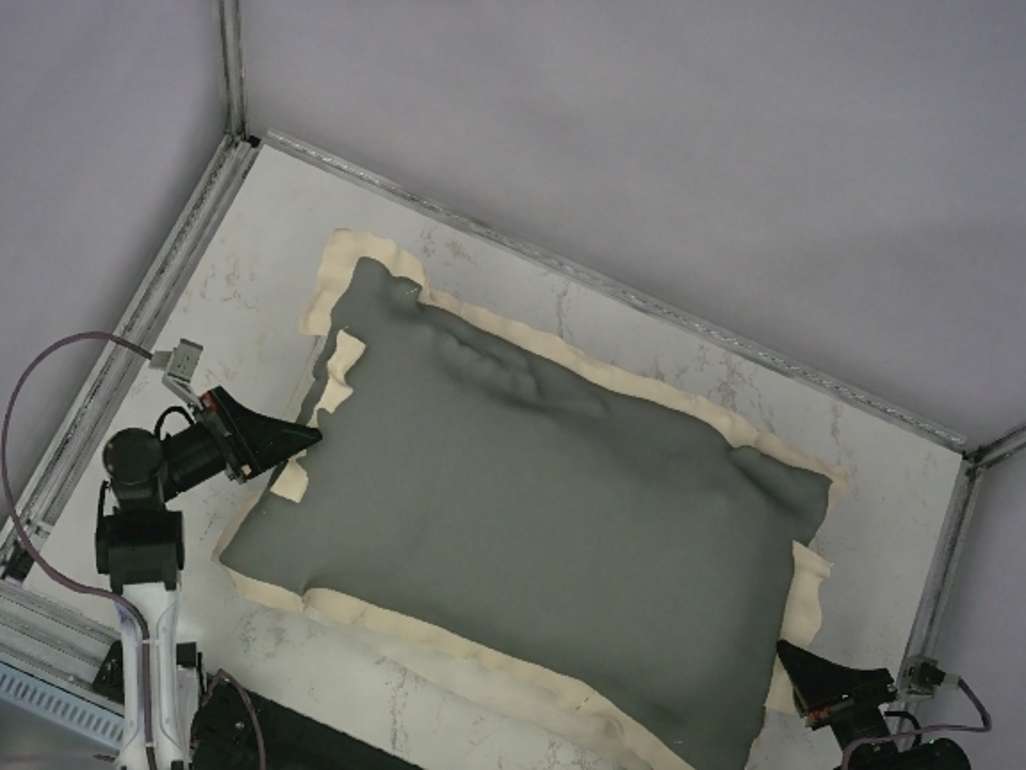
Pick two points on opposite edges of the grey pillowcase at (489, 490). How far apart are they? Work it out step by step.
Real size ≈ 63.6 cm
Edge pixels: (299, 411), (819, 628)
Size in the image = √((819 - 299)² + (628 - 411)²) = 563 px
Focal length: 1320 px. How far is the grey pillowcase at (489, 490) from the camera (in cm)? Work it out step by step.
Distance = focal length × real size / size in the image = 1320 × 63.6 / 563 = 149.1 cm
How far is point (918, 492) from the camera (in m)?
1.869
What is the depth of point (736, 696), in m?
1.462
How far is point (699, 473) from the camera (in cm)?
147.8
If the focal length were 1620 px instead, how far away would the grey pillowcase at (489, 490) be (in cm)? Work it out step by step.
Distance = focal length × real size / size in the image = 1620 × 63.6 / 563 = 183.0 cm
